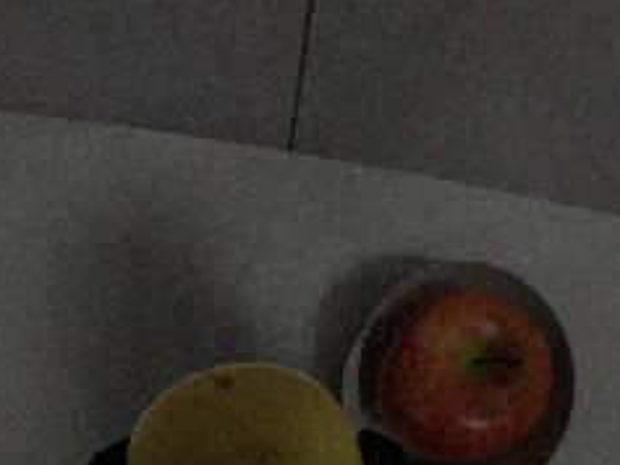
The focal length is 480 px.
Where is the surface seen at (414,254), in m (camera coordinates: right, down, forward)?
(0.062, 0.013, 0.281)

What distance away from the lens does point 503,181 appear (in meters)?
0.304

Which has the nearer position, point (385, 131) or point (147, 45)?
point (147, 45)

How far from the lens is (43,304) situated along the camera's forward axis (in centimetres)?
23.6

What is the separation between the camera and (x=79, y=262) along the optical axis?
0.250 metres

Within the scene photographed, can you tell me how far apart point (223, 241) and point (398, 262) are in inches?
4.03

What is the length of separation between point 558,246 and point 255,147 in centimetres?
21.5

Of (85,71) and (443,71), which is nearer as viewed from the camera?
(443,71)

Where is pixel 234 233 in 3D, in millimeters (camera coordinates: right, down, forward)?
(-43, 1, 272)

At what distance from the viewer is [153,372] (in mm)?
231

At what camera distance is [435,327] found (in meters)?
0.187

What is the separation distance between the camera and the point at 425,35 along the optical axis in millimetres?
208

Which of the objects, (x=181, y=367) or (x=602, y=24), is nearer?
(x=602, y=24)

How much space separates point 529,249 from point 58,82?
12.61 inches

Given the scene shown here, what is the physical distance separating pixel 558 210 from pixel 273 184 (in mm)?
202

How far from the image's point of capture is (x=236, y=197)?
283 millimetres

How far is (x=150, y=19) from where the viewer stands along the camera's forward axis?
213 mm

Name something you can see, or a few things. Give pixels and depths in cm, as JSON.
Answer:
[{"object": "red apple", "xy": [435, 408], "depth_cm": 17.3}]
